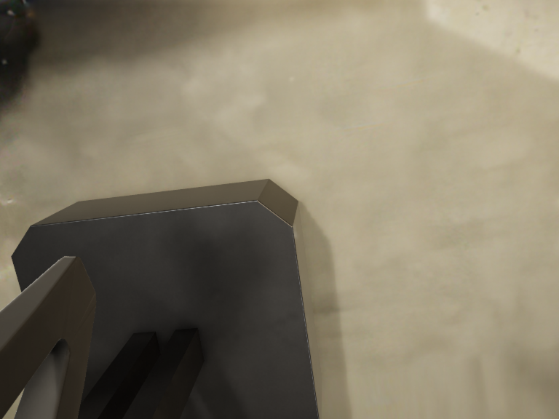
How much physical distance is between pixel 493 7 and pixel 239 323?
0.863 metres

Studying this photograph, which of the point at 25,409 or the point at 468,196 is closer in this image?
the point at 25,409

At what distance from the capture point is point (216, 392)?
1106mm

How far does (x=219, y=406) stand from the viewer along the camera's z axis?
111.5 centimetres

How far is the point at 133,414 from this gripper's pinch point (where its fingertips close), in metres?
0.810

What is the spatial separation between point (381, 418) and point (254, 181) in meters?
0.740

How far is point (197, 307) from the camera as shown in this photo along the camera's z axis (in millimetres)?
1056

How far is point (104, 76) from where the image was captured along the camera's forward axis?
1188 millimetres

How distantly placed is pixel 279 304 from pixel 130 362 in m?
0.311

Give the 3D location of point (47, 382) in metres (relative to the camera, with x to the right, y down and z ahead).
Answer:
(-0.041, 0.031, 0.089)

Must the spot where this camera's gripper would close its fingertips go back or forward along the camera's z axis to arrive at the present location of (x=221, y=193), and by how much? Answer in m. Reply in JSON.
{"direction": "forward", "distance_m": 0.997}

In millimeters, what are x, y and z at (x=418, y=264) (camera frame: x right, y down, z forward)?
(344, 136, 1238)

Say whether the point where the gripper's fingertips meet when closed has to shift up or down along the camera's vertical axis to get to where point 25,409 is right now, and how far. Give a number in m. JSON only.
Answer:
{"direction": "down", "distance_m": 0.021}

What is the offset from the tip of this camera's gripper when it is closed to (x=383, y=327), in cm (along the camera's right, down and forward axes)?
(25.5, 29.1, 119.1)

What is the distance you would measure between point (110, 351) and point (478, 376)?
0.919 meters

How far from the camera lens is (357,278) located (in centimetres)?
126.2

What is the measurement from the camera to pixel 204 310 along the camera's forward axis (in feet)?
3.467

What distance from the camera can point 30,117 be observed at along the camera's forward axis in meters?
1.231

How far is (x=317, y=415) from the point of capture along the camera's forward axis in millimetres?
1098

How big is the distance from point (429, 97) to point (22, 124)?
980 millimetres

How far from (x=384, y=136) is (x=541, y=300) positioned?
1.856 feet

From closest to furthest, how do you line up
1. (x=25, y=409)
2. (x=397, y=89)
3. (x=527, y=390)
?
(x=25, y=409) → (x=397, y=89) → (x=527, y=390)

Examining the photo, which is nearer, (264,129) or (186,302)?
(186,302)

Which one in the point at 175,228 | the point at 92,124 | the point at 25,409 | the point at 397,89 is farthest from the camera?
the point at 92,124

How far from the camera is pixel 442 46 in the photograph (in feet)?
3.618

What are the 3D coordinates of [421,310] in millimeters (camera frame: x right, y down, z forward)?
(360, 255, 1269)

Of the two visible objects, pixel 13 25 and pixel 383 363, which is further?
pixel 383 363
